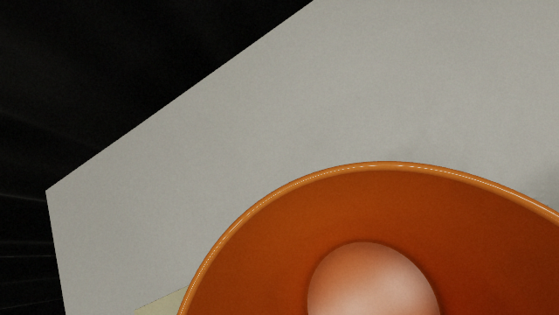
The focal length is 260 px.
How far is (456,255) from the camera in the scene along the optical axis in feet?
0.24

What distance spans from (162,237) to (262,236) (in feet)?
0.85

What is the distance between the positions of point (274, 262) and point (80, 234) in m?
0.34

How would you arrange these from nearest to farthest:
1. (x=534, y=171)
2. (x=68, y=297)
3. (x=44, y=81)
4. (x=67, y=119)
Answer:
1. (x=534, y=171)
2. (x=68, y=297)
3. (x=44, y=81)
4. (x=67, y=119)

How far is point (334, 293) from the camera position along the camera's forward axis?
0.376 feet

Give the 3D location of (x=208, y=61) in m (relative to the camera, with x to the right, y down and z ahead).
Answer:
(-0.158, -0.212, 0.581)

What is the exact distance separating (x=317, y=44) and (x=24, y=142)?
0.60 metres

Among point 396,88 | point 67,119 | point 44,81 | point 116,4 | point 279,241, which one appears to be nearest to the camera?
point 279,241

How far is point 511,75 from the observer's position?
23.8 cm

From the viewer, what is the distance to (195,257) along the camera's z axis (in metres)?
0.26

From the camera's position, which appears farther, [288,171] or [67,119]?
[67,119]

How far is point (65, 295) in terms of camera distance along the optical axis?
0.950ft

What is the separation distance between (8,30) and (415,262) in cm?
53.0

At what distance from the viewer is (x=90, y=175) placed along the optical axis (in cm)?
33.6

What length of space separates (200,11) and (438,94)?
438mm

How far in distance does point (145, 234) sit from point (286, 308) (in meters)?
0.24

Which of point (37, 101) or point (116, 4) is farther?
point (37, 101)

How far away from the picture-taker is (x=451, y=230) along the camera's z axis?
6.4 cm

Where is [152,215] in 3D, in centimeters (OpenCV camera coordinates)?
(-14.1, 6.5, 29.2)

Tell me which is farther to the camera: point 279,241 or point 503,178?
point 503,178

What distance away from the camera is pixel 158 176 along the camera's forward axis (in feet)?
1.01

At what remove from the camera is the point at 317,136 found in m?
0.27

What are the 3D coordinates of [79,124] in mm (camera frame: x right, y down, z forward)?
(-401, -66, 525)
